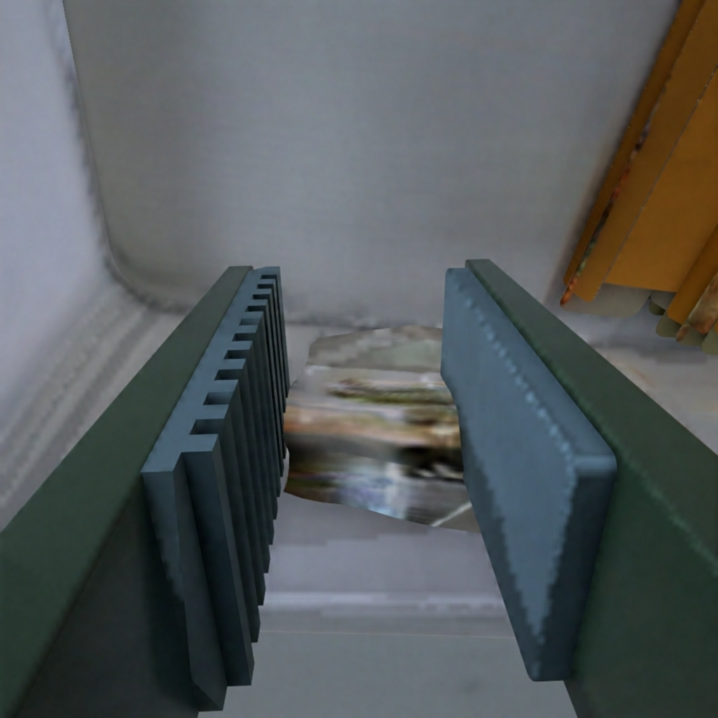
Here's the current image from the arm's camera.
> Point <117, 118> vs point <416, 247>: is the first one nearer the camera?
Yes
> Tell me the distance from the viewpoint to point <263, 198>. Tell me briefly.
144 mm.
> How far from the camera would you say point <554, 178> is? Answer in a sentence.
The camera is 143 mm from point <554, 178>.
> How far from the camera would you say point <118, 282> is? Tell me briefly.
About 158 mm.
